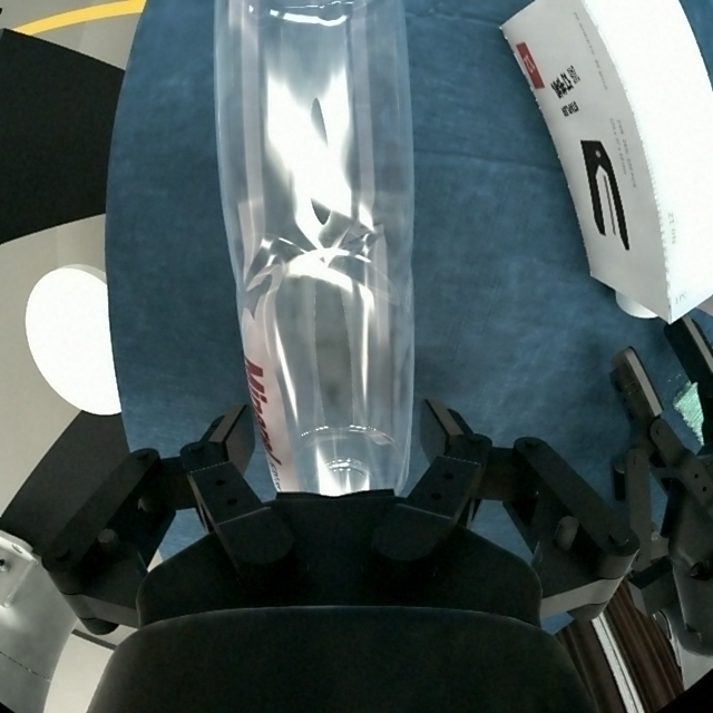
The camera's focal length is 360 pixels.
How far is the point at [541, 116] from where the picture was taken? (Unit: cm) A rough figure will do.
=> Approx. 12 cm.
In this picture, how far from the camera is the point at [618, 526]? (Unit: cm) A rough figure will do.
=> Approx. 6 cm.
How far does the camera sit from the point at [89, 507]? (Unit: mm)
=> Approx. 71 mm.
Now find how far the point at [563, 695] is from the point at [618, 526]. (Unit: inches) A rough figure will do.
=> Approx. 2 in.
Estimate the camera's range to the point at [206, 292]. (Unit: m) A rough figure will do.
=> Approx. 0.15 m.
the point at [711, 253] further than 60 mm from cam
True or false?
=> True.
